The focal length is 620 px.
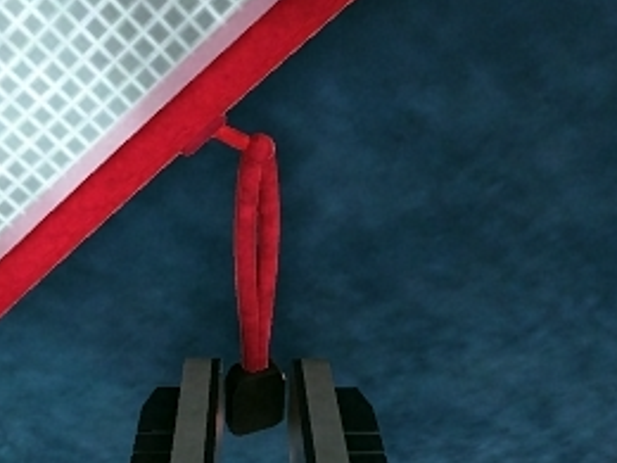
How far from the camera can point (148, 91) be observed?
0.291 feet

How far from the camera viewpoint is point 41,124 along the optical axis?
8.9cm

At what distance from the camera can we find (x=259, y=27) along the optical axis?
0.09m

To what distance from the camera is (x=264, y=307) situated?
0.373ft

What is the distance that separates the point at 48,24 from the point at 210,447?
67mm

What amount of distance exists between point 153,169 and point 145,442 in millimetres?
45

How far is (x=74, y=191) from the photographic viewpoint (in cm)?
9.3

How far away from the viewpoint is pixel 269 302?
11.4 cm

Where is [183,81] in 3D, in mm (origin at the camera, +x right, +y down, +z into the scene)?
(-18, -22, 88)

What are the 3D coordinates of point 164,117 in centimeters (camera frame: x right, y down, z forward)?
(-2.1, -1.7, 9.0)

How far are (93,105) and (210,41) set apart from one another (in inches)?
0.77

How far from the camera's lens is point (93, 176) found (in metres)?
0.09

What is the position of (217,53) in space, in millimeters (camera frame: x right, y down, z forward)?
(-13, -25, 87)

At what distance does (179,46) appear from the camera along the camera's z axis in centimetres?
8.7

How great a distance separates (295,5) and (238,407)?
0.248 ft

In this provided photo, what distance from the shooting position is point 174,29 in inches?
3.38
